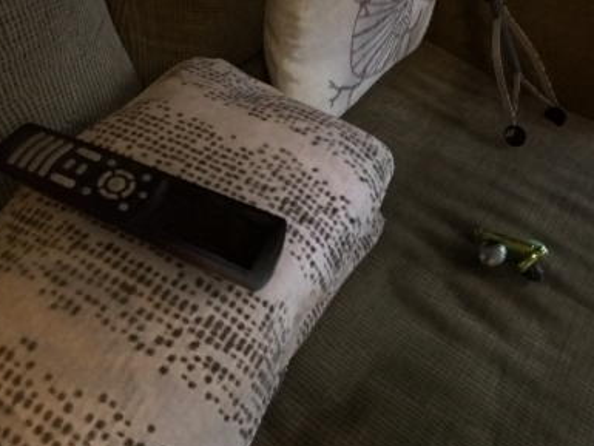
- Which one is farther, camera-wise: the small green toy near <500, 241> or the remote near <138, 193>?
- the small green toy
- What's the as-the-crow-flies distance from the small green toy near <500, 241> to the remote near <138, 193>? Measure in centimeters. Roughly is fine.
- 45cm
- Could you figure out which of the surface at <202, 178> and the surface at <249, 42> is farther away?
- the surface at <249, 42>
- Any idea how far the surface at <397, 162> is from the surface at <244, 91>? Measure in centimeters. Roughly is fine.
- 28cm
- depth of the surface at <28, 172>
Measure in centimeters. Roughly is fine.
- 34cm
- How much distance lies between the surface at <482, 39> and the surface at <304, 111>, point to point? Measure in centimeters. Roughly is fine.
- 52cm
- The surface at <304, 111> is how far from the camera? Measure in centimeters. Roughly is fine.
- 48cm
